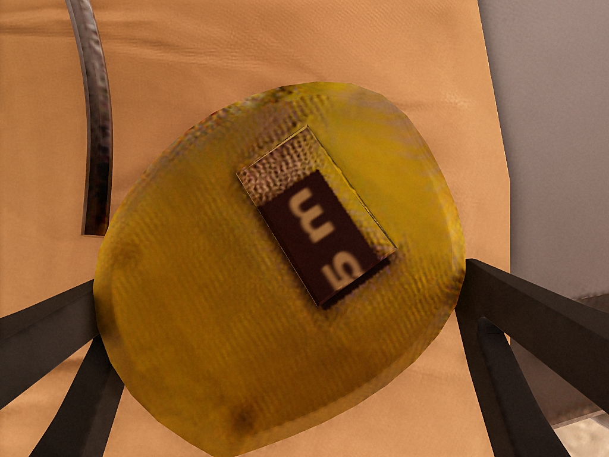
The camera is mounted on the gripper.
Compute the depth difference, point (126, 57) minus the yellow tape measure at (264, 327).
(a) 13.8cm (b) 25.0cm (c) 45.3cm (d) 7.7cm
=> (d) 7.7cm
distance camera point (206, 15)
(a) 51.1cm (b) 16.6cm (c) 29.1cm
=> (b) 16.6cm
What's the camera depth reading for point (207, 443)?
(a) 4.3cm (b) 8.5cm
=> (b) 8.5cm
